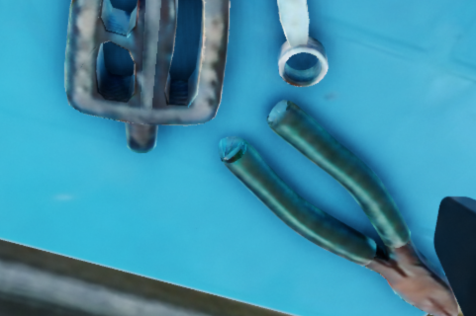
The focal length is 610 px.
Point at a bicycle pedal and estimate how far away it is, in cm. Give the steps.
Pixel: (136, 104)
Endpoints: (67, 28), (227, 42)
Span in the image = √((227 - 67)² + (42 - 28)²) = 161 px
True span ≈ 6.2 cm
Distance from the camera = focal length · true span / span in the image = 610 · 6.2 / 161 = 23.5 cm
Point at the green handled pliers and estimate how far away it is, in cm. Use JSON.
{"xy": [394, 263], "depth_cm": 31.6}
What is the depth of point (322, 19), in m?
0.249
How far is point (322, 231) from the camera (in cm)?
30.4
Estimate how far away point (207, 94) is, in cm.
24.9
